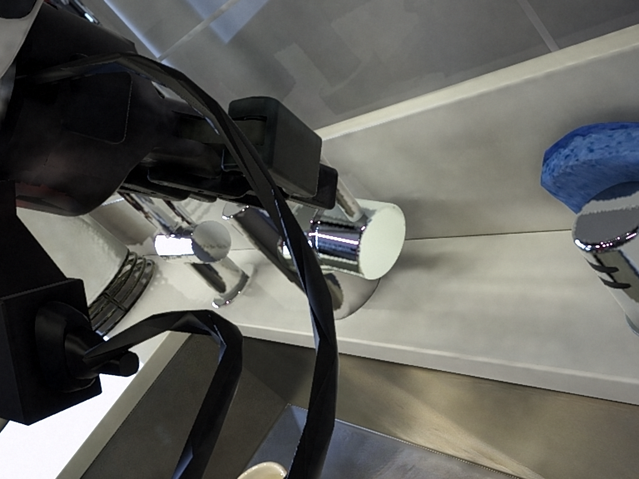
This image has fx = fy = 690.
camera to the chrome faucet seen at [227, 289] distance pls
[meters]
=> It's about 0.663 m away.
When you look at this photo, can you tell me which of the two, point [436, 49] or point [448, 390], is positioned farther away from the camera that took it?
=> Point [448, 390] is the more distant one.
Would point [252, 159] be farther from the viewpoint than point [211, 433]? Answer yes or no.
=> Yes
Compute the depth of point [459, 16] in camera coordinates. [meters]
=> That's 0.320 m.
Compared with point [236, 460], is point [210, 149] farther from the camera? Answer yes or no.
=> No
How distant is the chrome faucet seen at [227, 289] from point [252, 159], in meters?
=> roughly 0.505 m
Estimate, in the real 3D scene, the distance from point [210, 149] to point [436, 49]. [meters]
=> About 0.139 m.
